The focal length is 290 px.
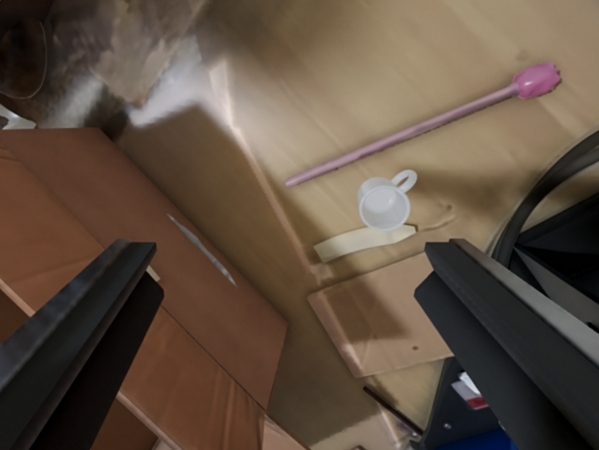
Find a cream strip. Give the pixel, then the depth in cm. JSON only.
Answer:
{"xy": [372, 238], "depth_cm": 27.4}

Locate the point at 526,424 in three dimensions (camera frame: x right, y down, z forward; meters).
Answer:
(0.041, 0.037, 0.064)

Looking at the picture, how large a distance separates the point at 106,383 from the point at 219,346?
0.571 ft

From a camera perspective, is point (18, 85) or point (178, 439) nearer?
point (178, 439)

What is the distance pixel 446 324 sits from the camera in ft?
0.286

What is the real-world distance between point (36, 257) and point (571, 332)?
0.197 metres

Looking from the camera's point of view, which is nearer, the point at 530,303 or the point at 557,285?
the point at 530,303

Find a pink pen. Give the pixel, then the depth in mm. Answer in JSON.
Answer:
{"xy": [532, 85], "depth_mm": 210}

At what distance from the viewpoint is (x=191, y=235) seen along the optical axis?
277 mm

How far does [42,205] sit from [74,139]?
0.099 m

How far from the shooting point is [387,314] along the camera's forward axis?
11.56 inches

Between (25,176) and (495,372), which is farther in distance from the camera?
(25,176)

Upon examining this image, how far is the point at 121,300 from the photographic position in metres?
0.064

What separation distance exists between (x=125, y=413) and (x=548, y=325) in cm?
39.0

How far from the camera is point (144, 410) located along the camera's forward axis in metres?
0.129

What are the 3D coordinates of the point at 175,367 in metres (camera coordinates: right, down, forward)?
(-0.074, 0.081, 0.169)

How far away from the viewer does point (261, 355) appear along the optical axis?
0.255m

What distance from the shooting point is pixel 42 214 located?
161 mm

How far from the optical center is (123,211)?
0.227 meters
